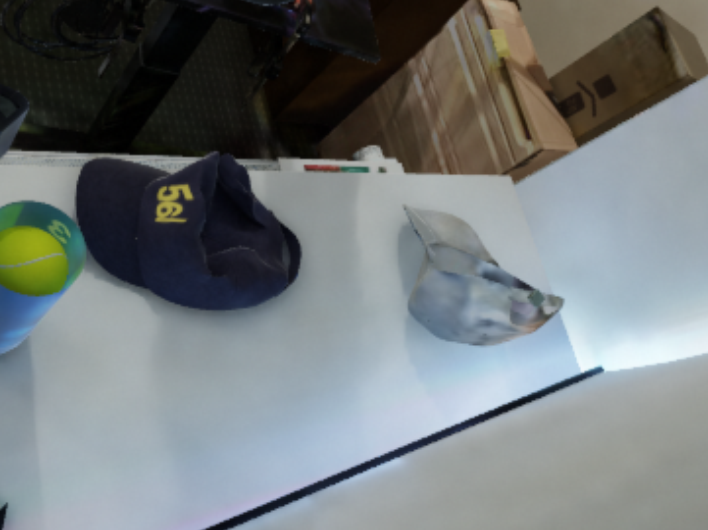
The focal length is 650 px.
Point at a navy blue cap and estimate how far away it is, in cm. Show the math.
Location: (185, 238)
Edge pixels: (185, 167), (192, 307)
Size in pixels = √((192 - 185)² + (307 - 167)²) = 140 px
Physical size ≈ 16.0 cm
Depth = focal length × physical size / size in pixels = 650 × 16.0 / 140 = 74.3 cm
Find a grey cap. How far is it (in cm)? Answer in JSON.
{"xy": [475, 309], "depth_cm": 84.8}
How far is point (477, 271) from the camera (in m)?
1.02
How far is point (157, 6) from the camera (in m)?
1.93
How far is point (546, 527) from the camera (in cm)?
28.0
